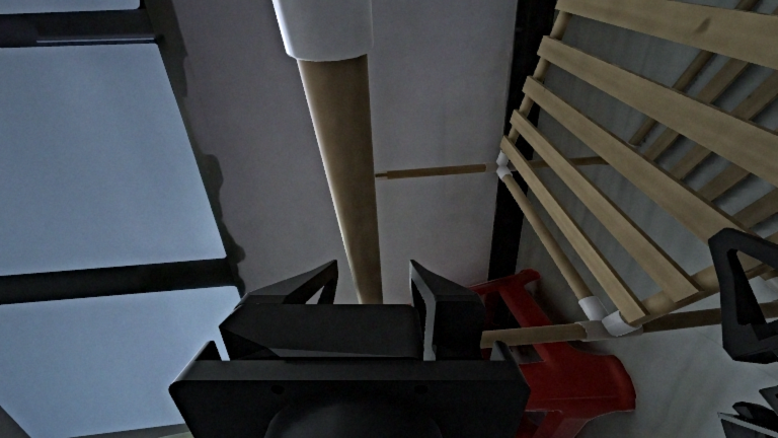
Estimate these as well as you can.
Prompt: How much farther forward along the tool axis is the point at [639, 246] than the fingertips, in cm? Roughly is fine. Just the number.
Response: 6

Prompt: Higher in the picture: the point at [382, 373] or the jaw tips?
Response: the jaw tips

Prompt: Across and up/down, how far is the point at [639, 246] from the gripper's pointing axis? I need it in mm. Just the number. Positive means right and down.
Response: +256, +16

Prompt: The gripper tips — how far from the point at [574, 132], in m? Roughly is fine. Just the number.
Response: 0.31

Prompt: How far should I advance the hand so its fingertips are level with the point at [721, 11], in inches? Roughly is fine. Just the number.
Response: 3

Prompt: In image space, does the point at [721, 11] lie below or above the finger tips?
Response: above

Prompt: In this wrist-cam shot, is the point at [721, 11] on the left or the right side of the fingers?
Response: right

